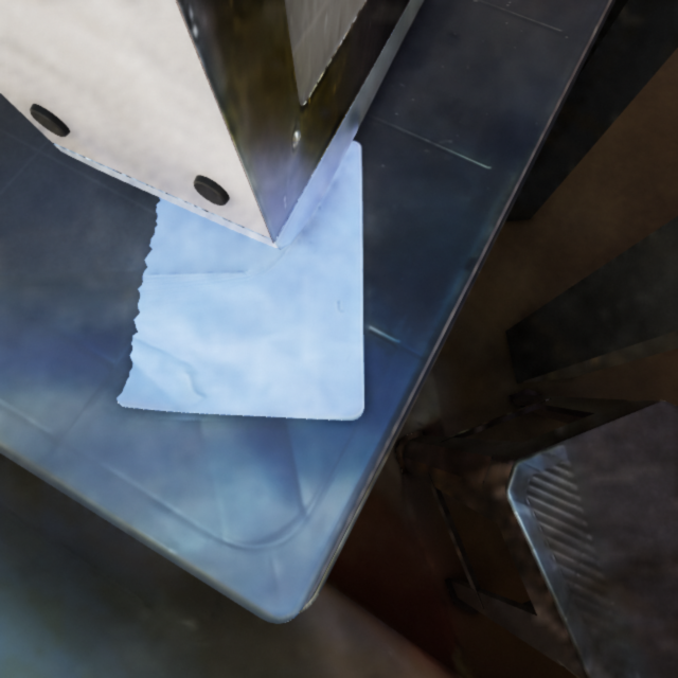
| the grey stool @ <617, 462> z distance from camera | 50.9 centimeters |
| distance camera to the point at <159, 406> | 27.2 centimeters |
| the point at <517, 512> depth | 49.4 centimeters |
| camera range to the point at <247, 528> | 26.4 centimeters |
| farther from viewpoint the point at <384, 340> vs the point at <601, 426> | the point at <601, 426> |
